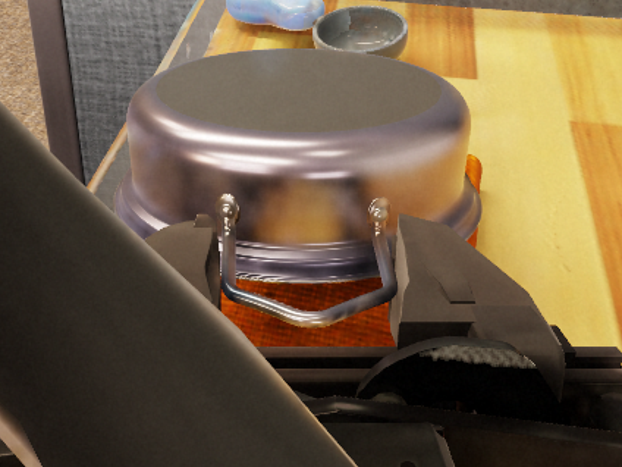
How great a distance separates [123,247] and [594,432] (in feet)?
0.33

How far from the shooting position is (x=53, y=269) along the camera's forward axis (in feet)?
0.08

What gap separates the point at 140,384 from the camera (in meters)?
0.03

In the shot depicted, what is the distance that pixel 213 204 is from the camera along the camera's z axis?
0.575ft

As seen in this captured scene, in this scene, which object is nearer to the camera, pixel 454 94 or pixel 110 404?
pixel 110 404

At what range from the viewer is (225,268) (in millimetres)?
163

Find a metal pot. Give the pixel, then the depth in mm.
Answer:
(225,141), 170 mm

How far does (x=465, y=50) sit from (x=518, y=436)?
0.24 m

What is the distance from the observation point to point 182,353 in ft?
0.08

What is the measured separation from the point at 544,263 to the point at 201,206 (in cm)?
10.4

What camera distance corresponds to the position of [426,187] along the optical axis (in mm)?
182

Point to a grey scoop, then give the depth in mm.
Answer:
(250, 5), 321 mm

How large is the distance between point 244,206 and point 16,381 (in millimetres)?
148

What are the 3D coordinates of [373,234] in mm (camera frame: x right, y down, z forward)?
(13, 0, 176)

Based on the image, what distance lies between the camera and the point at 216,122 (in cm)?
17.6

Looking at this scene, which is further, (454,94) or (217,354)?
(454,94)

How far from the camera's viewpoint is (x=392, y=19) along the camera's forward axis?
0.31 metres

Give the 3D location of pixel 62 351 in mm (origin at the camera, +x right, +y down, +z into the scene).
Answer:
(-8, 4, 25)
